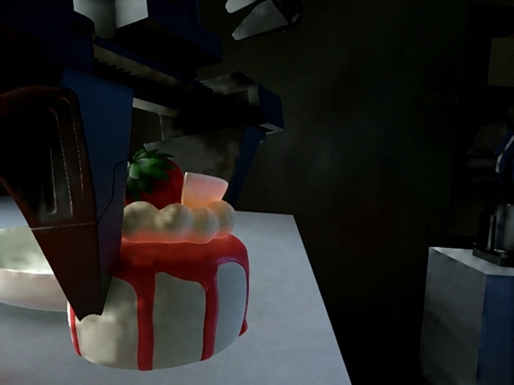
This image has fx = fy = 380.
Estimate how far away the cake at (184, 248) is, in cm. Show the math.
Actual size ≈ 6.8 cm
Opposite edges: (134, 369), (214, 177)
Size in the image = sqrt((214 - 134)^2 + (369 - 177)^2) = 208 px
Distance from the camera = focal length * actual size / size in the image = 380 * 6.8 / 208 = 12.4 cm
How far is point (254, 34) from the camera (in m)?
0.501
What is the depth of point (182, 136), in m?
0.188
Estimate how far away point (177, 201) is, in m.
0.137
